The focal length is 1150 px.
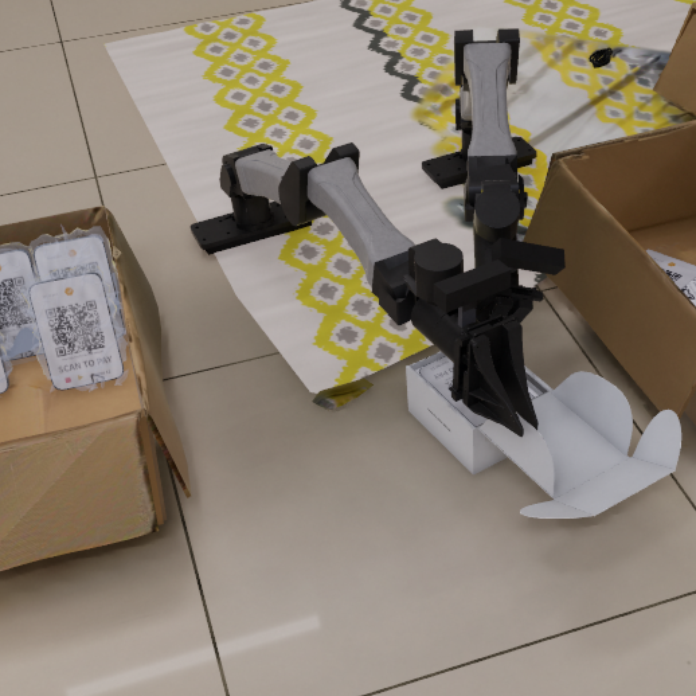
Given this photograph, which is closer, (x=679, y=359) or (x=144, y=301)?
(x=679, y=359)

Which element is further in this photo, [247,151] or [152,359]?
[247,151]

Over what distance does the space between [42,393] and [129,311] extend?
0.752 ft

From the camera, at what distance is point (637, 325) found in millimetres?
1526

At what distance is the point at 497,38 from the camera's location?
163.1 centimetres

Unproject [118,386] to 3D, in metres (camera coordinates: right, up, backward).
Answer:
(-0.315, -0.054, -1.630)

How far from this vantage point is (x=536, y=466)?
4.357 ft

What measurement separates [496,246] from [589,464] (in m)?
0.289

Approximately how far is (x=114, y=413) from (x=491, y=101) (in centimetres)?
66.0

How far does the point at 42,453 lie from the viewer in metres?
1.309

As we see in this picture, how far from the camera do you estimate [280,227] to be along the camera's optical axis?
1924 mm

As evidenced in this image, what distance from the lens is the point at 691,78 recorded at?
2066 millimetres

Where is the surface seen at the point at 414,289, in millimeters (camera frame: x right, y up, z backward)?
(79, 69, -1374)

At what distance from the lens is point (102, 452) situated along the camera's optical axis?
132.4cm

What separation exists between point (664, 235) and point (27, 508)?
42.25 inches

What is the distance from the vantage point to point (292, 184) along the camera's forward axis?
1570 millimetres

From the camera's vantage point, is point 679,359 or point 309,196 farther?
point 309,196
